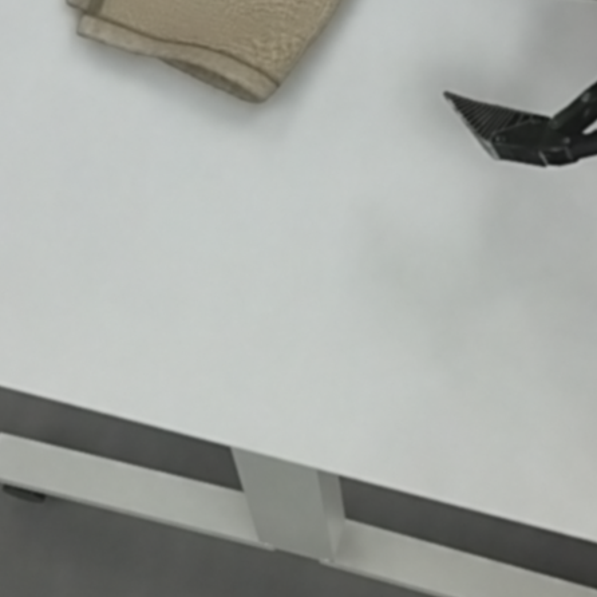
Let me know the depth of the spot at (63, 162). (in metres) No need to be exact.

2.0

The spot at (336, 340) — depth? (in metres) No need to be exact.

2.0

I want the one farther from the camera, the spot at (38, 138) or the spot at (3, 553).

spot at (3, 553)

